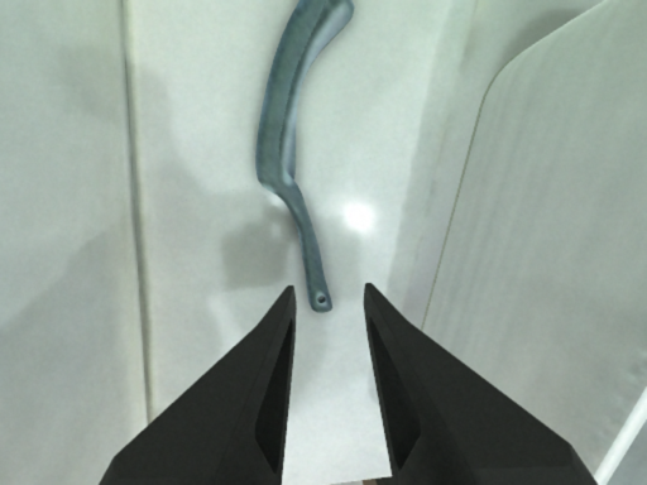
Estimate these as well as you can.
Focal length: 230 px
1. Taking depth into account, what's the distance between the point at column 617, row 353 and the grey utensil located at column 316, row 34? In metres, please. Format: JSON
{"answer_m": 0.227}
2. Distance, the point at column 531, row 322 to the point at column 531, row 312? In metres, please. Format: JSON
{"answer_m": 0.006}
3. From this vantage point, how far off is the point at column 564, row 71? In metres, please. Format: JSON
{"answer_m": 0.127}
